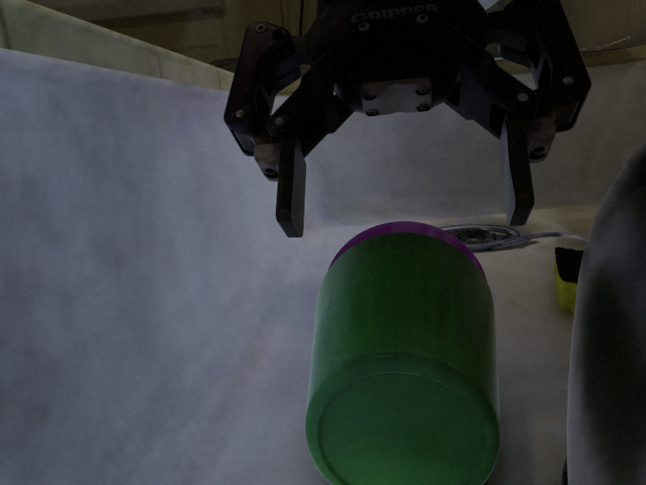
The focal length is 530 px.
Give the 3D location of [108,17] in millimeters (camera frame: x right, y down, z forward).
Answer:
(-693, -725, 1702)

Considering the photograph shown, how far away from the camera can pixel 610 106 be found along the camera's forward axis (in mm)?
636

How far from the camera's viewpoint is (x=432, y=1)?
23.8 cm

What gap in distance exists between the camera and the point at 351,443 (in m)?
0.160

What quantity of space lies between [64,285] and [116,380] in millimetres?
39

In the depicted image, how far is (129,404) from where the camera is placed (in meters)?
0.185

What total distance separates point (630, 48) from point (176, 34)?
4.785ft

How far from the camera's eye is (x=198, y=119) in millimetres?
344

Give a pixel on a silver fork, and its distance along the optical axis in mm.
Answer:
(579, 237), 469 mm

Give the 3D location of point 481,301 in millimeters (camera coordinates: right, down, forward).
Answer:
(59, 22, 196)

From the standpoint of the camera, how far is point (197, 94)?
352 mm

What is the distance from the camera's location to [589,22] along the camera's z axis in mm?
832

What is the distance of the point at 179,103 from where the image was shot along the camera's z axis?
1.025 ft

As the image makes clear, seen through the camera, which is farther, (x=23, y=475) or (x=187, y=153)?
(x=187, y=153)

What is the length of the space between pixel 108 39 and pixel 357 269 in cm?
18.6

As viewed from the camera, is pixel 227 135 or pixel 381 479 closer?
pixel 381 479

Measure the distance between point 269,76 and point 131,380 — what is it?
6.04 inches

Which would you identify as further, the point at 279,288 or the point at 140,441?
the point at 279,288
